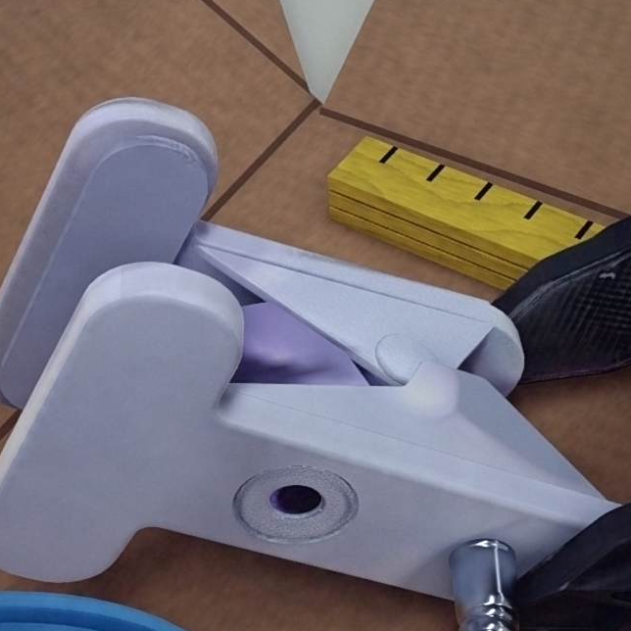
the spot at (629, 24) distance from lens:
16.0 inches
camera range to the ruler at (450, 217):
14.8 inches
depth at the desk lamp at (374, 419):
11.3 inches
